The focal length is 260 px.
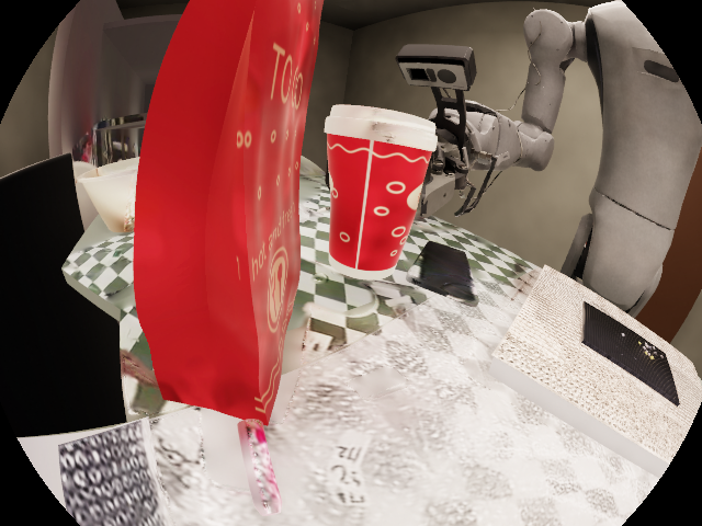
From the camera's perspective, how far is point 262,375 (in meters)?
0.130

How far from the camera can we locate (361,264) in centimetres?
20.3

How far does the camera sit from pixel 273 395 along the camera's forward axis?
5.66 inches

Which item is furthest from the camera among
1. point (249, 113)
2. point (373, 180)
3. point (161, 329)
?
point (373, 180)

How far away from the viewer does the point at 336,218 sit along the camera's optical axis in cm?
19.6

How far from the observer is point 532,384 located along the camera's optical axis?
0.152m

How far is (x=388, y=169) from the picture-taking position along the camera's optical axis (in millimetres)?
157

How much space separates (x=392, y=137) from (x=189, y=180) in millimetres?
114

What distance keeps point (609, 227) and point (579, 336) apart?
292 millimetres

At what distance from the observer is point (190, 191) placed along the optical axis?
0.091 metres

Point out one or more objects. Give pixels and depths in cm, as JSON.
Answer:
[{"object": "black rectangular board", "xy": [612, 349], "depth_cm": 17.0}, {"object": "black phone", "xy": [446, 276], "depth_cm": 30.6}, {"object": "red paper carrier bag", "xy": [211, 115], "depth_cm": 7.8}, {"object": "pink strip", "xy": [256, 455], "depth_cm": 10.1}]

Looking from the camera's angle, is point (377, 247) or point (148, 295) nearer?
point (148, 295)

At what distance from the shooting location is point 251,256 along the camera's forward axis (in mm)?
93

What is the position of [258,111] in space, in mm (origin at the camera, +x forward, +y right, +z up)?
(75, -32, 52)

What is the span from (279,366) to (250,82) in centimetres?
16.0

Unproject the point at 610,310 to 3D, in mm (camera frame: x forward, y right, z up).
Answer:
(253, 400, -74)

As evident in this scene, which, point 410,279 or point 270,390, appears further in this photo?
point 410,279

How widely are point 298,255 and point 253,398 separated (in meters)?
0.113
